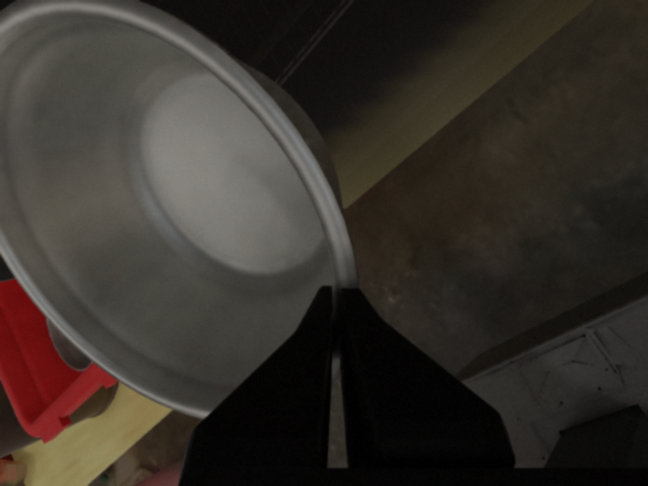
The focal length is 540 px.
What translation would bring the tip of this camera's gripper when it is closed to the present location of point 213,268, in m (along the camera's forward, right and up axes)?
(0.079, -0.052, 0.005)

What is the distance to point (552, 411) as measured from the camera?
0.80 meters

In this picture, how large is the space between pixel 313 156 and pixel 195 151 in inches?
3.79

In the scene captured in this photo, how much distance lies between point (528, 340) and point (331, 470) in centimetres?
87.7

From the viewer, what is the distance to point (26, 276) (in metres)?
0.20

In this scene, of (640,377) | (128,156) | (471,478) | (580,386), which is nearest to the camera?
(471,478)

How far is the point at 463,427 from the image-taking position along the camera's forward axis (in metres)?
0.08

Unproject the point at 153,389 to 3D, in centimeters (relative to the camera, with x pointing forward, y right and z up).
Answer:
(20.7, -6.6, -5.6)

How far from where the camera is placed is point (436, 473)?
0.07 metres

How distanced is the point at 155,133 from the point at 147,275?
0.06 m

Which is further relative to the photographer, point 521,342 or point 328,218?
point 521,342

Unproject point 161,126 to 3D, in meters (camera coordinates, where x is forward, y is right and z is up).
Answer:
(0.209, -0.063, 0.046)

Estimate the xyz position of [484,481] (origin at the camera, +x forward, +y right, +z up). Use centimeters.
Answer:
(7.4, 2.2, -3.3)

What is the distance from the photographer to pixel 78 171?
21.0 cm

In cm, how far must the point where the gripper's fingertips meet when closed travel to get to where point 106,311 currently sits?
11.1

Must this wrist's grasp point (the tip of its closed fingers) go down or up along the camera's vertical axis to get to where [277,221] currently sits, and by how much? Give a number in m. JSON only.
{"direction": "up", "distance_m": 0.024}

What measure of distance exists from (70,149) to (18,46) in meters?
0.06

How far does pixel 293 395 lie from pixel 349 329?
28 mm

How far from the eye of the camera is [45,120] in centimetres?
18.8

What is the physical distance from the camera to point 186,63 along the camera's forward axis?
0.19m

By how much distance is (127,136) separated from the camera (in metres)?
0.21

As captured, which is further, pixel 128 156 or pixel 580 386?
pixel 580 386

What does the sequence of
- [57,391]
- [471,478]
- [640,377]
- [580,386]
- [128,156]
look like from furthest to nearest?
[57,391]
[580,386]
[640,377]
[128,156]
[471,478]

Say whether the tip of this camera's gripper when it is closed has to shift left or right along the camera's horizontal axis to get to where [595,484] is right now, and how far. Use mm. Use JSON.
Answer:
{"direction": "right", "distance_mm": 34}

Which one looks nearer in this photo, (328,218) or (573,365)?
(328,218)

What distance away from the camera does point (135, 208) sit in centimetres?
22.9

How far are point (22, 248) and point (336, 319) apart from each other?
0.13m
